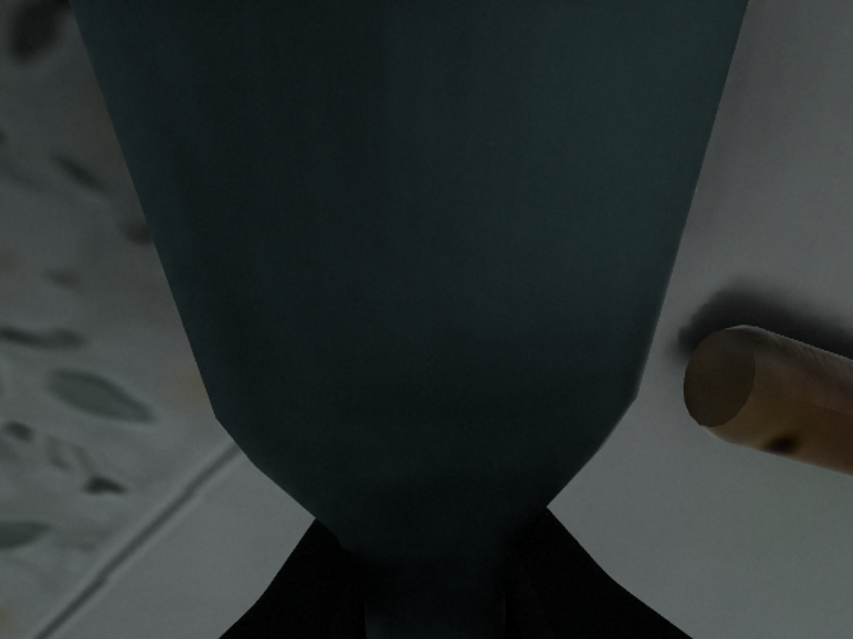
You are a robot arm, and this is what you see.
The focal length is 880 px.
Looking down the gripper's axis, the fingertips are behind the green hand fork @ (804, 418) by 3.2cm.
The lateral offset of the green hand fork @ (804, 418) from the gripper fingertips is 6.7cm to the right.
